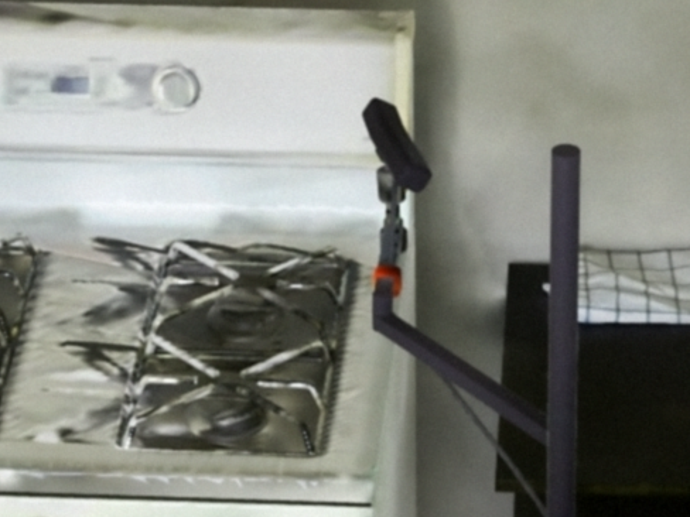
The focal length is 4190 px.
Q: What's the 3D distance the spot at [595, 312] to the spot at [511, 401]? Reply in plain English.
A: About 3.1 ft apart.
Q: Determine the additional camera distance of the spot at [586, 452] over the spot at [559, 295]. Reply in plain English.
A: by 2.7 ft
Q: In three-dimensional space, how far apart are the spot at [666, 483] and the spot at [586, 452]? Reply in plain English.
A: 0.4 ft or so.
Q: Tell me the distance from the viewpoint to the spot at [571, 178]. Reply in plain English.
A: Looks like 13.7 ft.
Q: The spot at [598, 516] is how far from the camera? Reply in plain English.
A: Depth: 16.6 ft.
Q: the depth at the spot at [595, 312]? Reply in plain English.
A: Depth: 17.4 ft.
